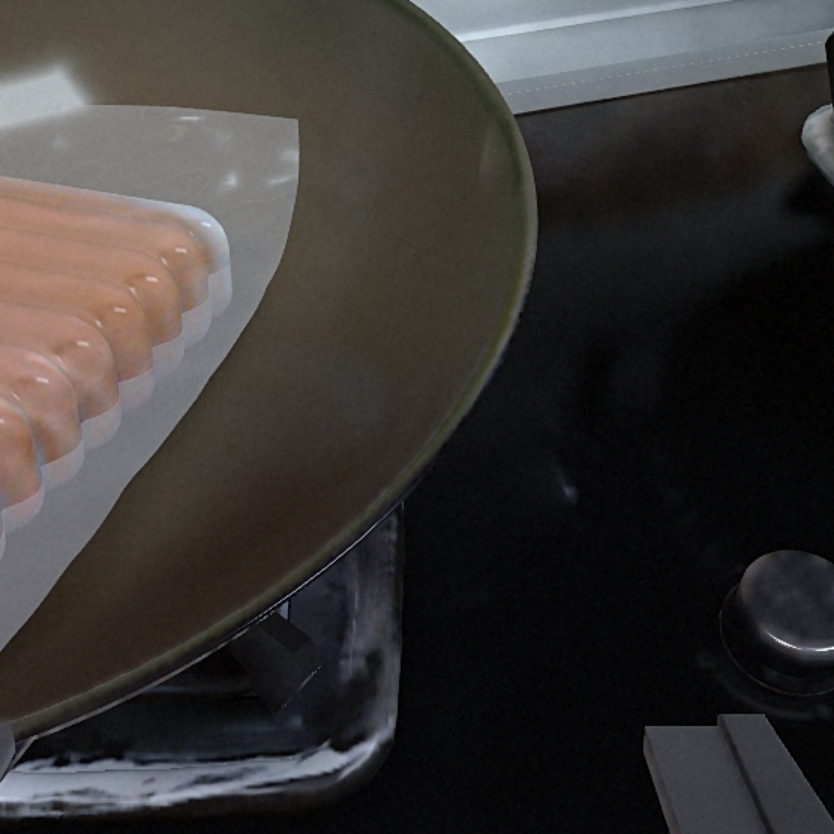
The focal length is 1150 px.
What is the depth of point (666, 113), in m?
0.63
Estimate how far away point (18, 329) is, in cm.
32.3
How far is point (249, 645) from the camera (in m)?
0.36
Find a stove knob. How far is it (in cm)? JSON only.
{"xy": [806, 608], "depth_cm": 38.5}
